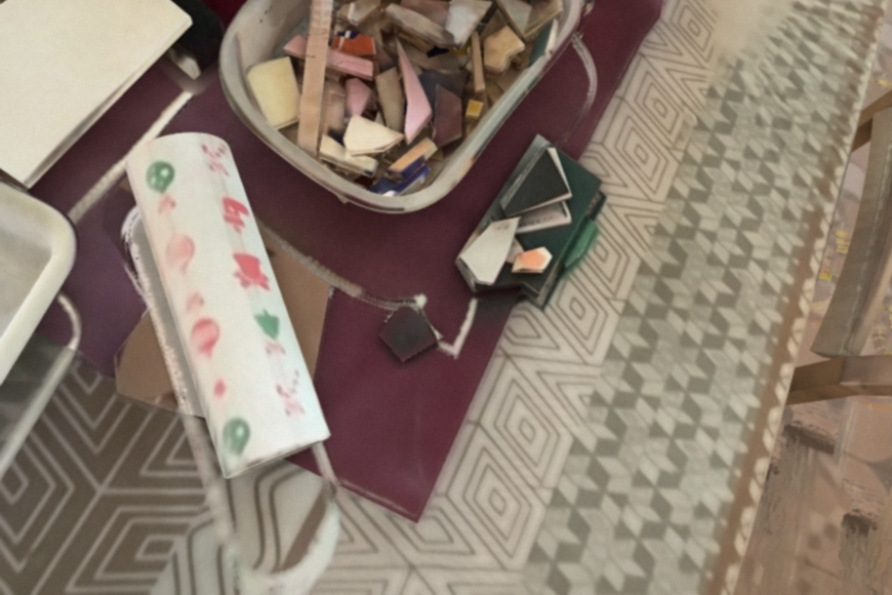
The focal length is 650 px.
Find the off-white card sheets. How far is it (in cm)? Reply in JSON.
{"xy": [57, 16], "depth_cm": 44.4}
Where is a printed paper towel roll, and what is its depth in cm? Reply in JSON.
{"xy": [247, 406], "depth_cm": 38.6}
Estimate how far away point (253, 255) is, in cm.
42.3
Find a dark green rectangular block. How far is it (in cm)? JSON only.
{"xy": [534, 231], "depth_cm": 52.8}
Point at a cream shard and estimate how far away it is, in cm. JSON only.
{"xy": [371, 139], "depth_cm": 48.0}
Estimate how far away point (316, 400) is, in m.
0.419
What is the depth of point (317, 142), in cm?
49.0
